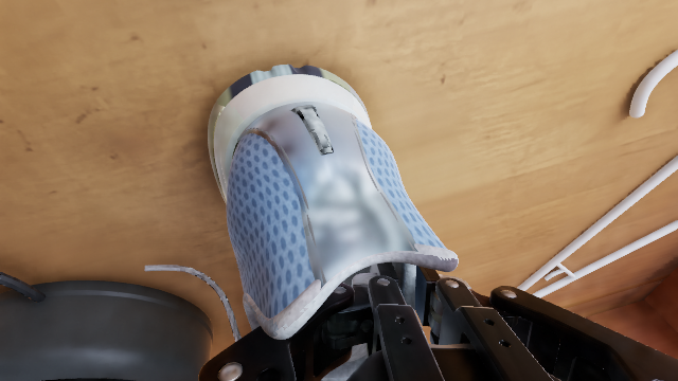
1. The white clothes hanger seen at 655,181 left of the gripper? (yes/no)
No.
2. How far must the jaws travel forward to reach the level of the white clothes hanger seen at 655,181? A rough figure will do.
10 cm.
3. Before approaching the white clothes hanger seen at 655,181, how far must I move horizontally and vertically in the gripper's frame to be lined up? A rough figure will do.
23 cm to the right, 3 cm up.
